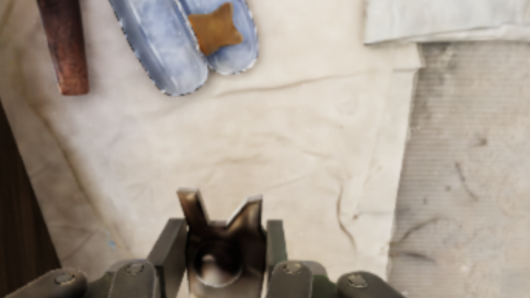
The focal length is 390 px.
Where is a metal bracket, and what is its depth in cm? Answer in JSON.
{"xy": [240, 249], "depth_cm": 15.5}
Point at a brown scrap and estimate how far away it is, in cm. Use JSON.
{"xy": [214, 34], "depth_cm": 41.0}
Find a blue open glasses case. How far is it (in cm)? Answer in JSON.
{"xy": [181, 65], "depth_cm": 42.0}
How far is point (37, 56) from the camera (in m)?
0.43
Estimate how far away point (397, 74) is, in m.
0.42
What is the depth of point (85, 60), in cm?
41.2
